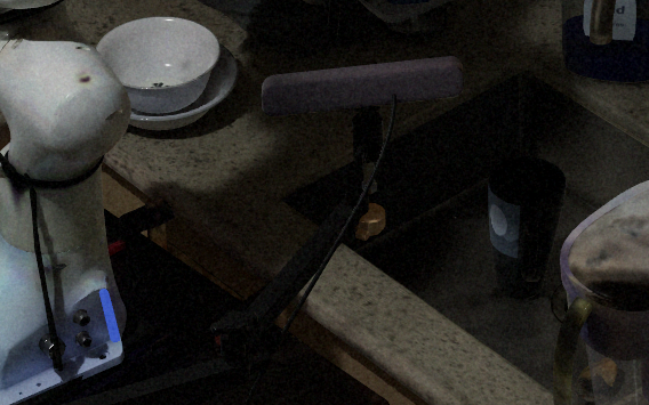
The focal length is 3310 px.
- Euclidean distance the black mug located at [526, 213] to the white bowl located at [186, 51]: 48 cm.
- depth reading for the point at [171, 333]: 353 cm.
- Euclidean the point at [255, 276]–the faucet located at [602, 35]: 49 cm.
- lens-to-white bowl located at [186, 51] distance: 393 cm.
